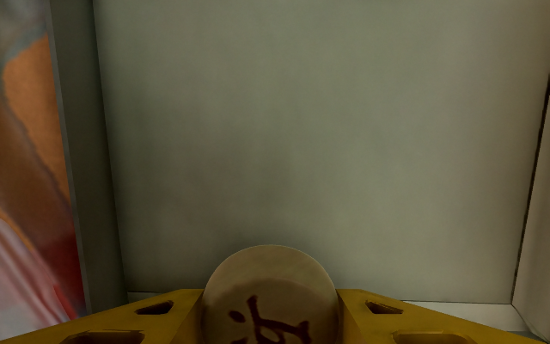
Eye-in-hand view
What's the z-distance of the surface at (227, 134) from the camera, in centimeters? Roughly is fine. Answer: 10 cm
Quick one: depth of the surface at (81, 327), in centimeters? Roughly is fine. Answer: 6 cm
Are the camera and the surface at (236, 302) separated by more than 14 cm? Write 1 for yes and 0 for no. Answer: 0
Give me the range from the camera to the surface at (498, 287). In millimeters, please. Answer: 112 mm
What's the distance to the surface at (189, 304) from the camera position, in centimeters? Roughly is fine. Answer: 7 cm
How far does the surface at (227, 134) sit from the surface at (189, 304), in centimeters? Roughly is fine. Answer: 4 cm
